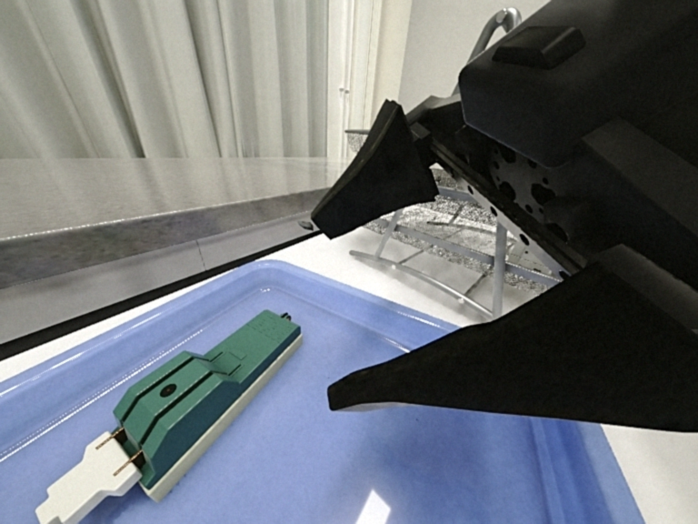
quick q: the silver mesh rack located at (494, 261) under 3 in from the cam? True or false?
false
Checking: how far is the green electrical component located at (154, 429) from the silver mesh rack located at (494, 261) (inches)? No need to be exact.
Close to 11 in.
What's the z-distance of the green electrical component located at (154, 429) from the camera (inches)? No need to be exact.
Maybe 4 in.
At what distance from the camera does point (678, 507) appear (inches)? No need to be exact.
The camera is 5 in from point (678, 507).
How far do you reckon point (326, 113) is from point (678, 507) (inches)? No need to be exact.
Roughly 53 in in a straight line.
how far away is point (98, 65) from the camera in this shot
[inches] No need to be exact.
About 20 in from the camera.
